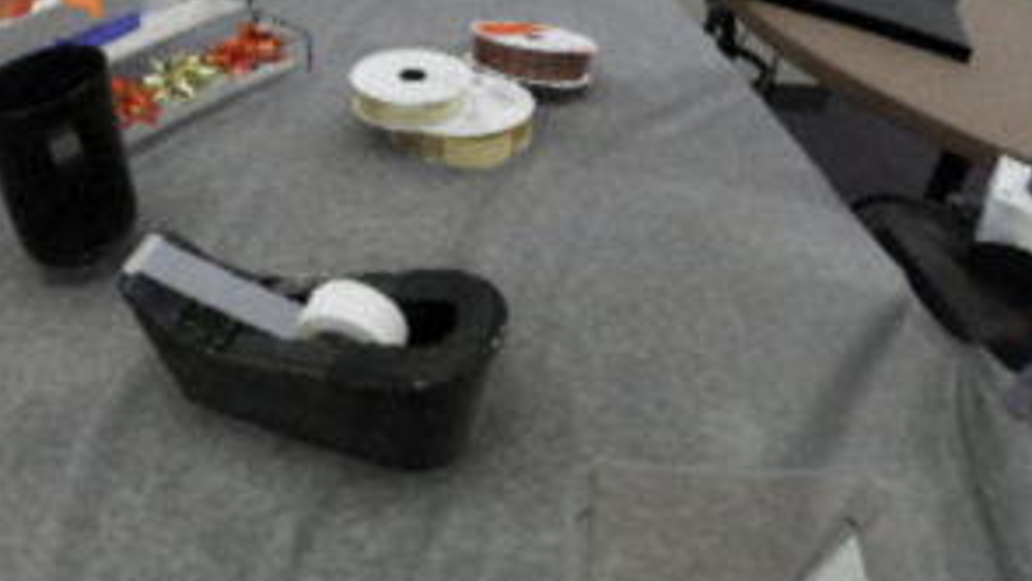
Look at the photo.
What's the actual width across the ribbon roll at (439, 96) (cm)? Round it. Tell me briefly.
Roughly 7 cm.
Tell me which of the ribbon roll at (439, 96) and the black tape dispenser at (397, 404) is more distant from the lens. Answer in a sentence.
The ribbon roll, it's more distant.
